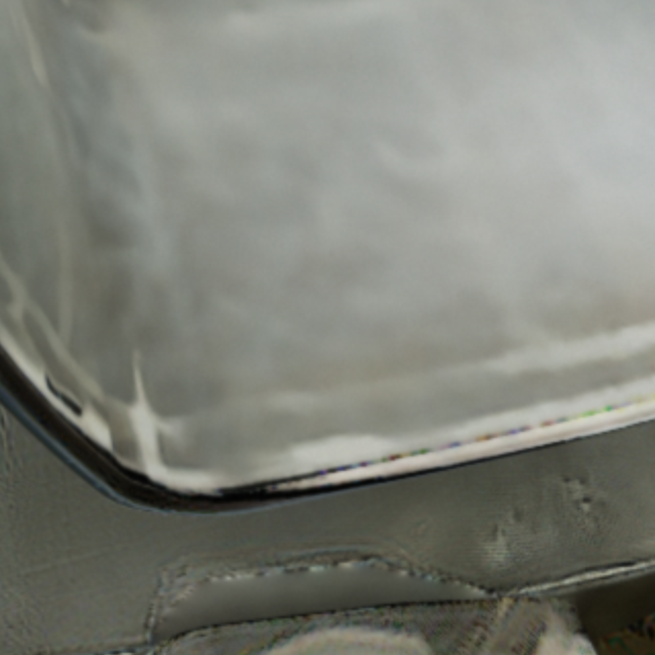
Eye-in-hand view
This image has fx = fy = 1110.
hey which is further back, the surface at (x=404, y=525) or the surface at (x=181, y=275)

the surface at (x=404, y=525)

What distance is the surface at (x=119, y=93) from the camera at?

23.5 cm

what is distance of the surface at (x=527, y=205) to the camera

23.0 cm

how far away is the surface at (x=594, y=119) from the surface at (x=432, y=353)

6.7 cm

